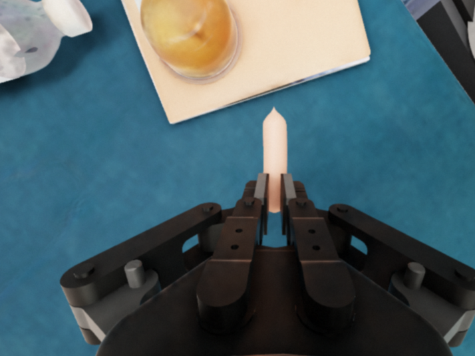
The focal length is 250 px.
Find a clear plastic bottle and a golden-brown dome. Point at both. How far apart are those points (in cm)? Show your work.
Clear plastic bottle: at (17, 48), depth ~ 20.4 cm
Golden-brown dome: at (179, 40), depth ~ 19.6 cm
Difference in the image plane ~ 13.5 cm
Depth difference = 20.4 - 19.6 = 0.8 cm
Straight-line distance = sqrt(difference in the image plane**2 + depth difference**2) = sqrt(13.5**2 + 0.8**2) = 13.5 cm
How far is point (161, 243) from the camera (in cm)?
8.8
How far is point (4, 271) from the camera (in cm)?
28.7
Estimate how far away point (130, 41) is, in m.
0.247
